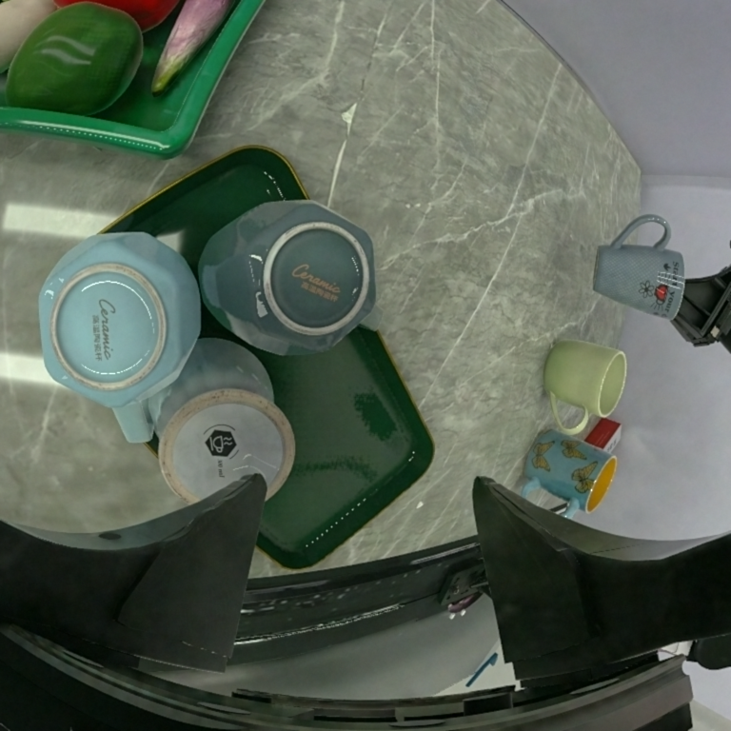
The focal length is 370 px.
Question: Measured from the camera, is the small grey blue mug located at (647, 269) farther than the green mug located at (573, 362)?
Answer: No

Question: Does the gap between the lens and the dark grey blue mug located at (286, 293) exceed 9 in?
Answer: No

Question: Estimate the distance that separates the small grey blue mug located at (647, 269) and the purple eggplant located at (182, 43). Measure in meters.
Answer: 0.404

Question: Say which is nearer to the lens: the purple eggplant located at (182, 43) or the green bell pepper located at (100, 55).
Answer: green bell pepper

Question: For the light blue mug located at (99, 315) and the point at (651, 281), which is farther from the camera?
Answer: point at (651, 281)

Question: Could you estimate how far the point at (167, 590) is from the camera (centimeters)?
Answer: 6.5

